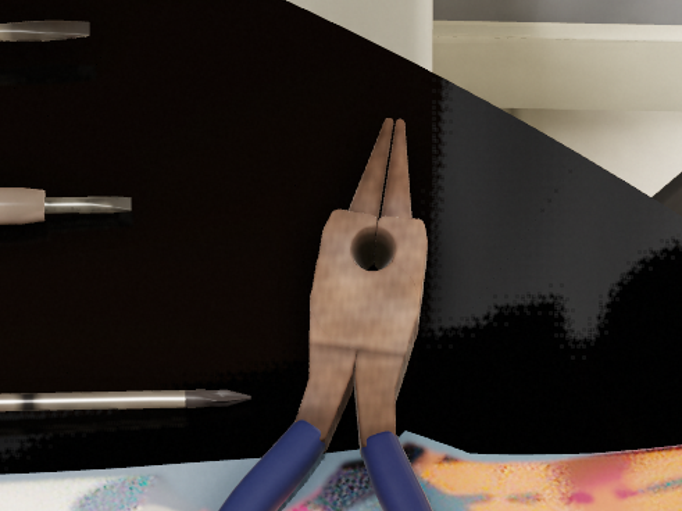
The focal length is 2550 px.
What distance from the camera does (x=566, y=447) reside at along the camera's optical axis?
0.43 metres

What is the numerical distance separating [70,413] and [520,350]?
7.7cm

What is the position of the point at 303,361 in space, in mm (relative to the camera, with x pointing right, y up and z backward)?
(-6, -18, -435)

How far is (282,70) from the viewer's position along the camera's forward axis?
0.46m

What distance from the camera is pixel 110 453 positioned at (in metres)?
0.43

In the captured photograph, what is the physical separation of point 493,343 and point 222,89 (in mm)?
70

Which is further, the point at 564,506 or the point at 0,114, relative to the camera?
the point at 0,114

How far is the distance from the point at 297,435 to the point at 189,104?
0.07 m

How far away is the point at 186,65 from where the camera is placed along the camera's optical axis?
1.522ft

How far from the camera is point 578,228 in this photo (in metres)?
0.45

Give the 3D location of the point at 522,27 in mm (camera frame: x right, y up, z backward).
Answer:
(94, 118, -1312)

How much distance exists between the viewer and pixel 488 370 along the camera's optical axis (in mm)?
434

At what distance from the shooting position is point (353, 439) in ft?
1.40

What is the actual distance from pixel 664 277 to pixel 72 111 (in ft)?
0.36

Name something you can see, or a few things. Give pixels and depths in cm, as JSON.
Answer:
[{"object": "pliers", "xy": [357, 343], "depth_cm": 42.4}, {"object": "tester screwdriver", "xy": [14, 211], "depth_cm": 44.2}]

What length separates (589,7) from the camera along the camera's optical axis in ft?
4.27

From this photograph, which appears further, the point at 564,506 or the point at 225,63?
the point at 225,63
